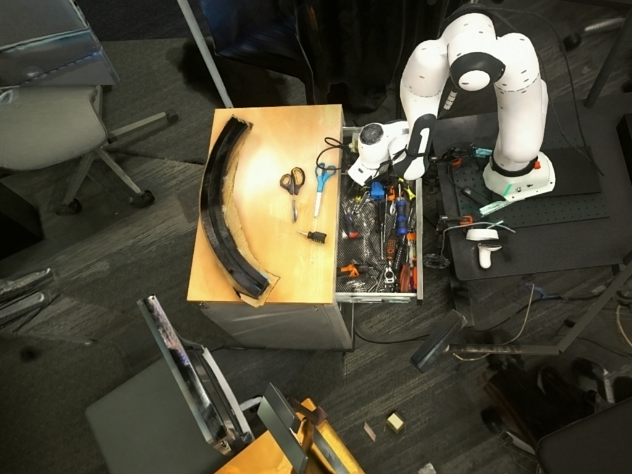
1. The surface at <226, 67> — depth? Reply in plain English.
The estimated depth of the surface at <226, 67> from the camera is 10.5 feet.
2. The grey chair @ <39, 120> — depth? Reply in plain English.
The estimated depth of the grey chair @ <39, 120> from the camera is 8.6 feet.
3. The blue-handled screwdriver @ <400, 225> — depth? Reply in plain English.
The estimated depth of the blue-handled screwdriver @ <400, 225> from the camera is 6.0 feet.
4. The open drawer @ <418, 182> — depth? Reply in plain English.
The estimated depth of the open drawer @ <418, 182> from the camera is 6.1 feet.
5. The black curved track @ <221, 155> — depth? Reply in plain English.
The estimated depth of the black curved track @ <221, 155> from the camera is 6.1 feet.
